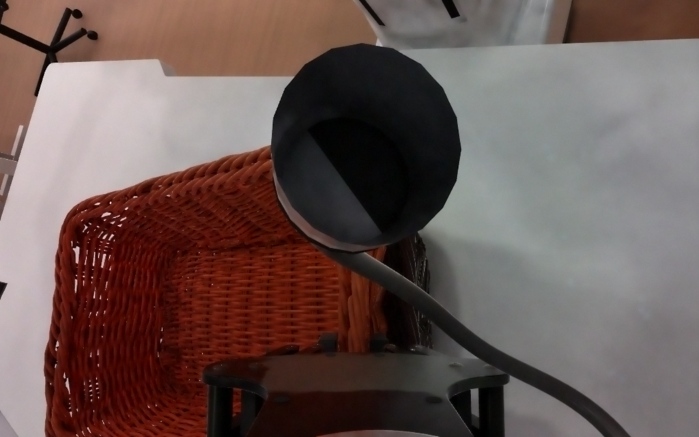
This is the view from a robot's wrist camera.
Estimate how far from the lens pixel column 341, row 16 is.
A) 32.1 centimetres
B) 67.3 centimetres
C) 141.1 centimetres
C
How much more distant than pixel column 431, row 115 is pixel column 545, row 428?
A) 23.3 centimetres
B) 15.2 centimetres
A
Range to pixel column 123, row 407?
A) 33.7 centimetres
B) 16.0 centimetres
A
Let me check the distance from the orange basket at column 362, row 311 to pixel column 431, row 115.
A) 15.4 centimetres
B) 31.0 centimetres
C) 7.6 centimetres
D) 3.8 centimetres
A
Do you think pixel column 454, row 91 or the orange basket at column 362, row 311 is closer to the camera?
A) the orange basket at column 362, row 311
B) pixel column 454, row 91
A
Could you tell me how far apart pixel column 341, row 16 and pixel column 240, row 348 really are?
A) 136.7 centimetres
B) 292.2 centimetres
A
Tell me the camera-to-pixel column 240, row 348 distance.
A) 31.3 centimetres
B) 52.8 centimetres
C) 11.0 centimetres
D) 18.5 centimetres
A
